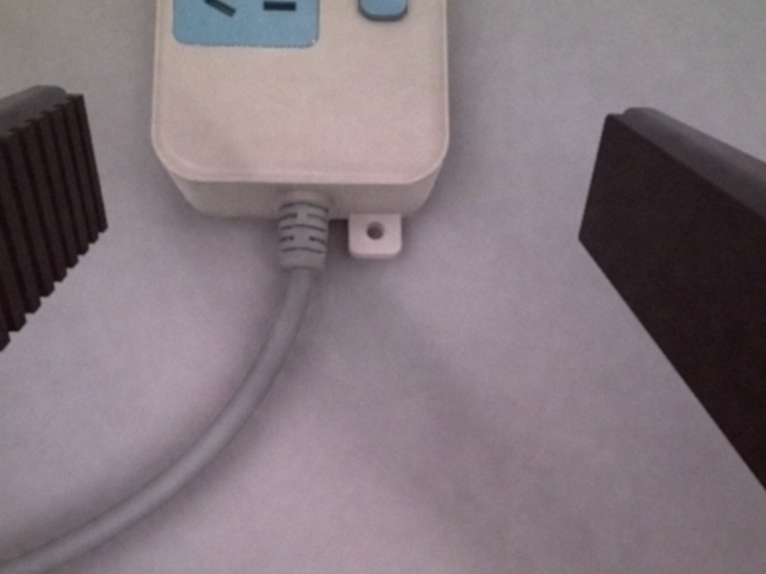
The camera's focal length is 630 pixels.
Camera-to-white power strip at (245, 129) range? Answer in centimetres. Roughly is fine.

approximately 15 cm

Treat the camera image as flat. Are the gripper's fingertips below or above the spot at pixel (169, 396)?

above

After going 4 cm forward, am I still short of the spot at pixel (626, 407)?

nope

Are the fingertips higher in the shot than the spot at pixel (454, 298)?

yep

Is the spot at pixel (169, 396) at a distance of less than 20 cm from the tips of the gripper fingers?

yep

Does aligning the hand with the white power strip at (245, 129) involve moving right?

nope

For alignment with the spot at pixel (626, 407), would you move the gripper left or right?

right

